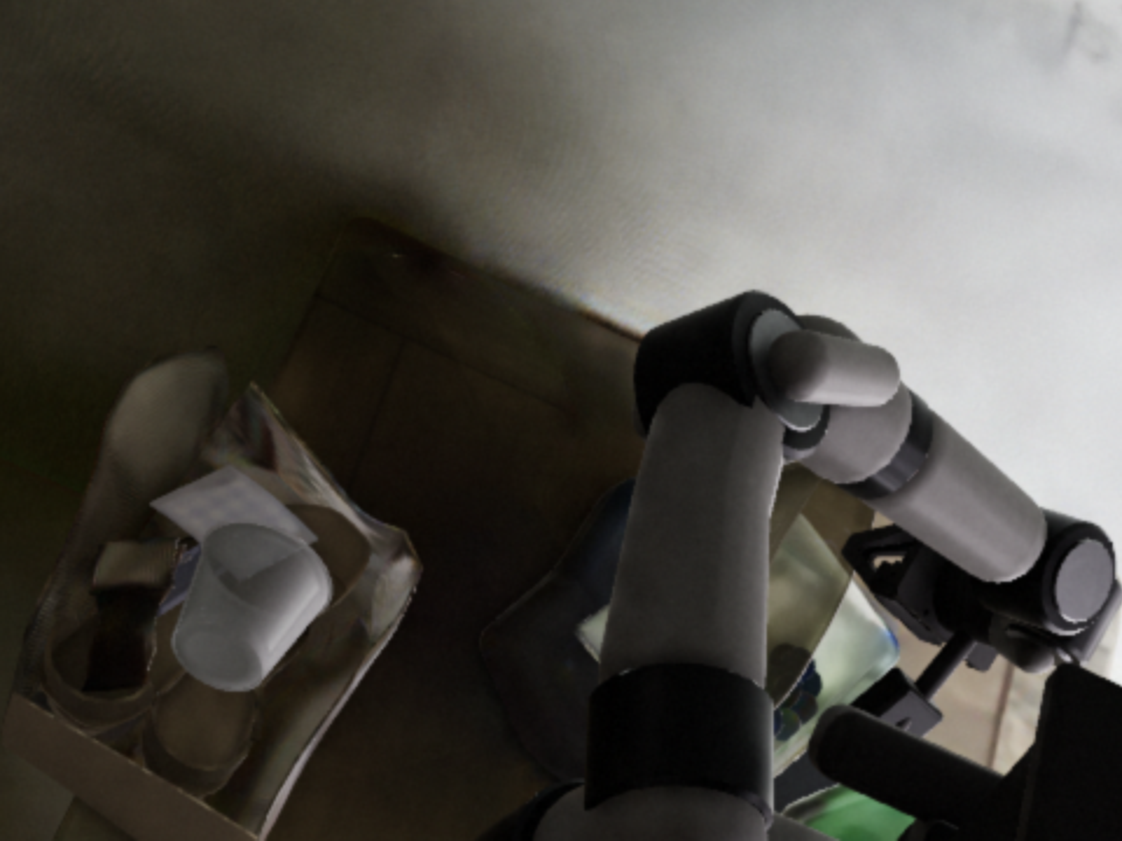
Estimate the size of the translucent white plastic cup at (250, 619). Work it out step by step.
Real span ≈ 10.3 cm
Opposite edges: (228, 691), (279, 528)
Span in the image = √((279 − 228)² + (691 − 528)²) = 171 px
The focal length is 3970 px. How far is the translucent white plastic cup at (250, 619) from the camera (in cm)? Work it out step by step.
Depth = focal length × real span / span in the image = 3970 × 10.3 / 171 = 239.1 cm
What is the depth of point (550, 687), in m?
2.560
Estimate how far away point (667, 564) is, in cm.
187.6
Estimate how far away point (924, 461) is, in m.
2.080
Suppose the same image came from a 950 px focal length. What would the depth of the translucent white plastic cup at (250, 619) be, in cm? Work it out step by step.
Depth = focal length × real span / span in the image = 950 × 10.3 / 171 = 57.2 cm
